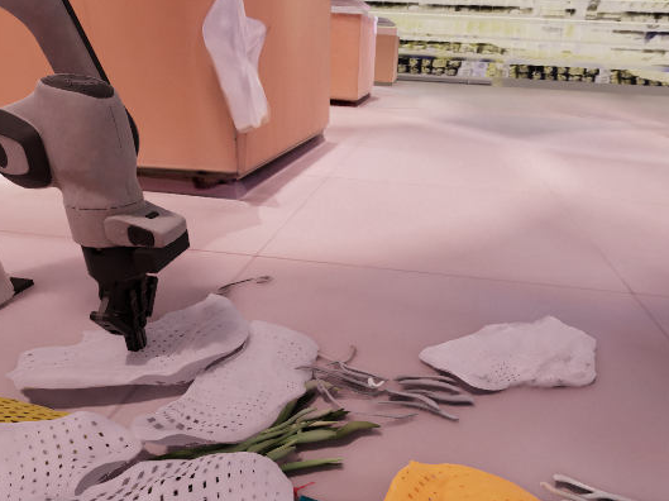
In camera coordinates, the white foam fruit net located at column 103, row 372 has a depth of 0.61 m.
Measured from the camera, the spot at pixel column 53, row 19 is 0.65 m away.
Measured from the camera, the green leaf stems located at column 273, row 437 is 0.54 m away.
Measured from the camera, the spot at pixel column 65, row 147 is 0.55 m away.
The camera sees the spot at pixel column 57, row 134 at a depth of 0.55 m.
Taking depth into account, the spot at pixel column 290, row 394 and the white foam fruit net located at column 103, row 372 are 0.23 m apart.
